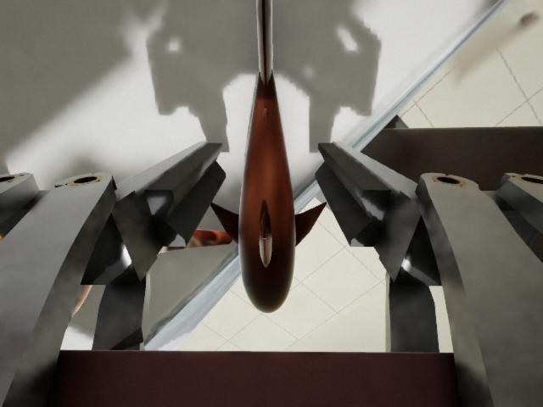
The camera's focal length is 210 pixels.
How far are you from the spot at (499, 127)? Measure from the fingertips. -> Around 33.8 cm
In this wrist-cam shot, should you move up or down to point straight at the spot at (382, 162)? -> Down
For the next grasp on the spot at (506, 139), shift left or shift right? -> Right
how far till the fingertips are even with the spot at (382, 162) -> Around 31.4 cm
need to line the fingers up with the spot at (382, 162), which way, left or right? -> Right
How much reach is still needed along the approach axis to get level with the spot at (506, 139)? -> Around 13.9 cm
